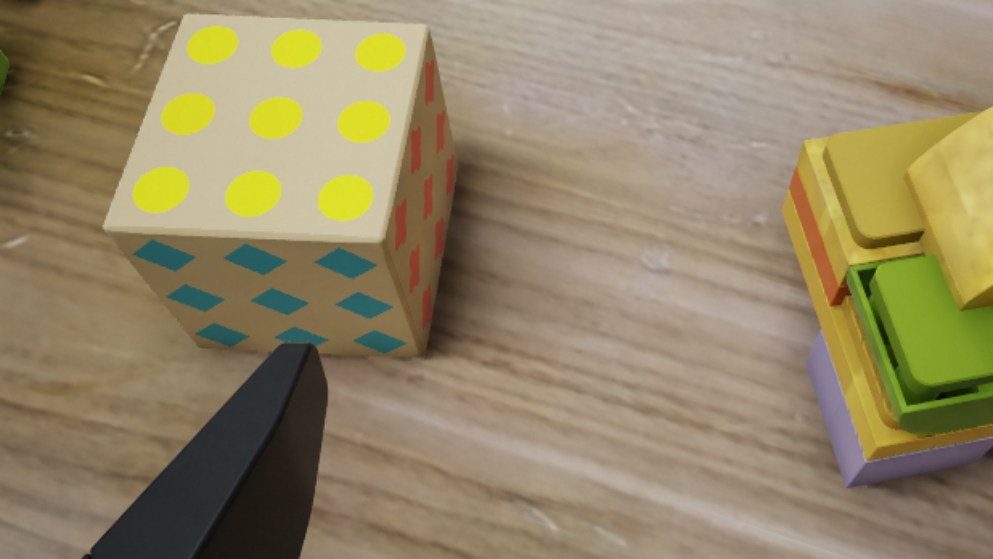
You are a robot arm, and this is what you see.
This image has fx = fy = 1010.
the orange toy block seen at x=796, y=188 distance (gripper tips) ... 0.111 metres
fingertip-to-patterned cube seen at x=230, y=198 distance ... 0.112 metres
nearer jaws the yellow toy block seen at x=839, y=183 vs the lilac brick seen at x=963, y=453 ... the yellow toy block
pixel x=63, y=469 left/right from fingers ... 0.131 metres left
